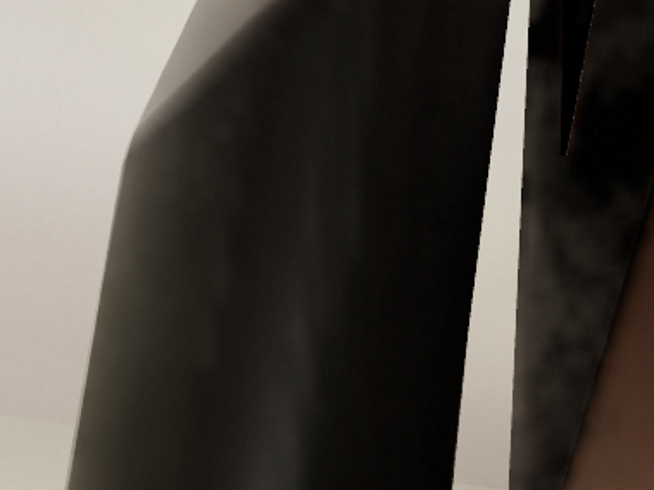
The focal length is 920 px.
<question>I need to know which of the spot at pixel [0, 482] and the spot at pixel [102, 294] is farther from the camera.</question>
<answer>The spot at pixel [0, 482]</answer>
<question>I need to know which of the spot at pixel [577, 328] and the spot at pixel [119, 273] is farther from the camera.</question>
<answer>The spot at pixel [577, 328]</answer>
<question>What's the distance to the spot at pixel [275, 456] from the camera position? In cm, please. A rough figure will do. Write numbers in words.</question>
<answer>Two centimetres</answer>
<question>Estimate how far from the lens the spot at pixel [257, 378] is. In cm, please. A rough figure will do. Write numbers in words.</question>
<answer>Two centimetres</answer>
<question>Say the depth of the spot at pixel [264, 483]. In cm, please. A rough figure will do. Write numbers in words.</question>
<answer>Two centimetres</answer>
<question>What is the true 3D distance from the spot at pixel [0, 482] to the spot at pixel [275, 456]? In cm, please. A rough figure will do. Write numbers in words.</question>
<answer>One hundred ninety-nine centimetres</answer>
